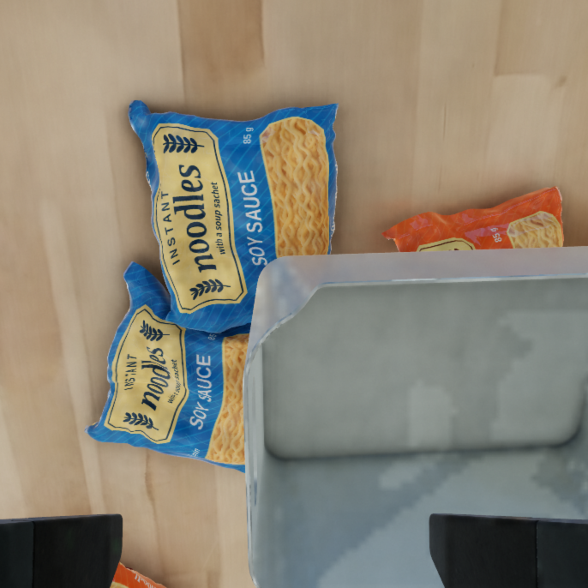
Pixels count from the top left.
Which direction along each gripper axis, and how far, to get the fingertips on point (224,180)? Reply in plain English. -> Go 26 mm to the left, 123 mm up and 150 mm forward.
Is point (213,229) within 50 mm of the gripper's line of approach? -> No.
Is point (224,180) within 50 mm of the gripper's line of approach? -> No.
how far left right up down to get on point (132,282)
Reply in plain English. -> 83 mm to the left and 67 mm up.
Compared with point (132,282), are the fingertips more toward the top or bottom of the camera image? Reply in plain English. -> The fingertips are nearer the bottom of the camera image than point (132,282).
